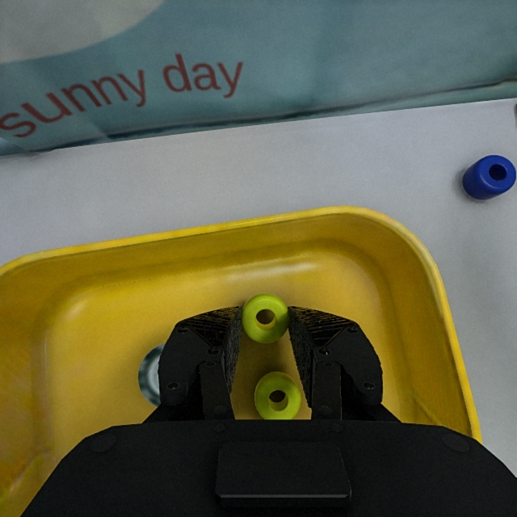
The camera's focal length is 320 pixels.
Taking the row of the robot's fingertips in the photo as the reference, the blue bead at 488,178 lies above it.
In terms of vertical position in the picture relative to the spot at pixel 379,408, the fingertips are further up.
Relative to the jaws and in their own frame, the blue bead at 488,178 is 14.9 cm right, 8.1 cm up and 3.7 cm forward.
